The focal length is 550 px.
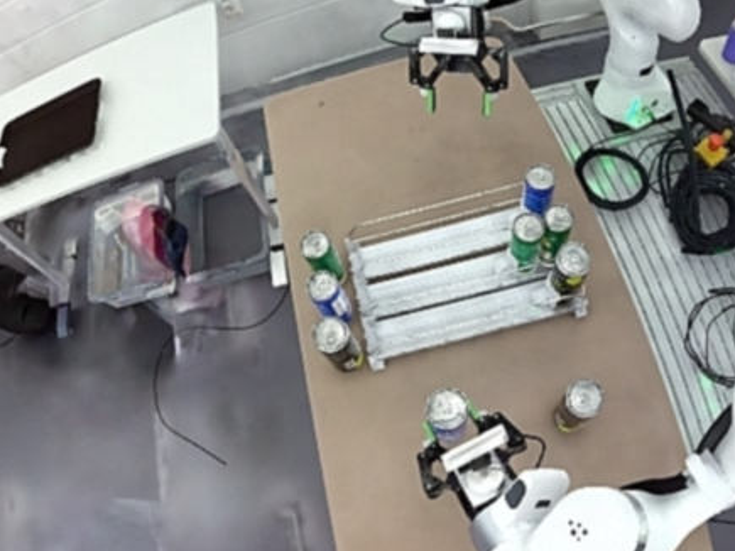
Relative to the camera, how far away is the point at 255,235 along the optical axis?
216.9cm

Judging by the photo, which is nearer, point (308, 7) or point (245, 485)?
point (245, 485)

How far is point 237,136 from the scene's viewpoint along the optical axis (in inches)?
95.56

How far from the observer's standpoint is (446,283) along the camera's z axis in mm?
958

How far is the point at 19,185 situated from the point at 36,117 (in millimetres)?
269

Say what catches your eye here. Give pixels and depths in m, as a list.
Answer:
- white can rack [414,332]: 0.930 m
- black soda can [568,256]: 0.797 m
- translucent box [190,185]: 2.228 m

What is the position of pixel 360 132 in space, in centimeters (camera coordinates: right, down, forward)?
(-1.3, -30.6, 114.8)

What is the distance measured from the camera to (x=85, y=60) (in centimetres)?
152.0

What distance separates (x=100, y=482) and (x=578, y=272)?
186.4cm

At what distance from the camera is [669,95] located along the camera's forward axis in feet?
3.76

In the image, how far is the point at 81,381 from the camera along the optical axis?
6.617 ft

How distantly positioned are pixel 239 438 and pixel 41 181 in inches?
42.39

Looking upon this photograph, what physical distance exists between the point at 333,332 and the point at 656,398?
547mm

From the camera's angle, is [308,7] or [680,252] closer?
[680,252]

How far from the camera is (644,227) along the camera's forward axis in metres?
1.09

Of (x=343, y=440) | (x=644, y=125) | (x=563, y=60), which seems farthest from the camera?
(x=563, y=60)

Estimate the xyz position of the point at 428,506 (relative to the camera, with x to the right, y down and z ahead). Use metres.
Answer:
(0.100, 0.363, 0.810)

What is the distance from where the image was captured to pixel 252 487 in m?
1.74
